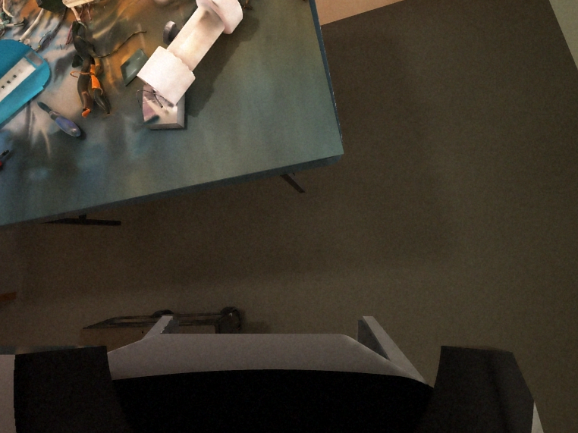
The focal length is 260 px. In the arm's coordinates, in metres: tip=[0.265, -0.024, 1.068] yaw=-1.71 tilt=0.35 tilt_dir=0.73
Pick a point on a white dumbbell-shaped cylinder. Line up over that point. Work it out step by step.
White dumbbell-shaped cylinder: pixel (165, 71)
Where the gripper would land: (339, 243)
Offset right in the picture ≈ -0.223 m
Offset up in the picture ≈ 0.283 m
Picture right, in the arm's axes = (cos(yaw), sin(yaw)) = (cos(-1.71), sin(-1.71)) = (-0.139, -0.990)
Picture up, in the arm's axes = (-sin(yaw), cos(yaw)) = (0.990, -0.139)
Move = offset right × picture right + offset up × picture up = -0.223 × (-0.139, -0.990) + 0.283 × (0.990, -0.139) = (0.311, 0.181) m
New position = tip + move = (0.265, -0.024) + (0.311, 0.181) = (0.576, 0.157) m
Length of the move = √(0.311² + 0.181²) = 0.360 m
Already lined up (within 0.02 m)? 0.360 ≥ 0.02, so no
